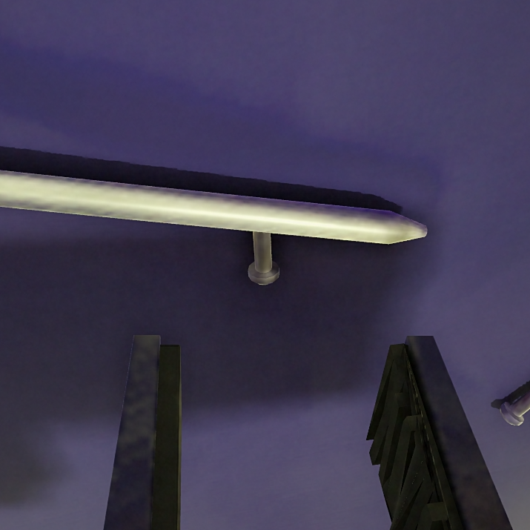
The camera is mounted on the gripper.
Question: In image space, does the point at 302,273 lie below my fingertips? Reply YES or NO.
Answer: NO.

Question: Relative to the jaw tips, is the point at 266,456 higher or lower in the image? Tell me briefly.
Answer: In the image, the point at 266,456 appears lower than the jaw tips.

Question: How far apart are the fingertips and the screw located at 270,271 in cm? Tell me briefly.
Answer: 1.8 centimeters away.

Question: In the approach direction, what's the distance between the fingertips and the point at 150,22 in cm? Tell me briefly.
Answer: 1.7 centimeters ahead.

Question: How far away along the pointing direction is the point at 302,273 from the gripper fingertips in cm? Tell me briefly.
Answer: 2.0 centimeters or so.

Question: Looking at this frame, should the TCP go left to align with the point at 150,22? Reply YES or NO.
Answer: YES.

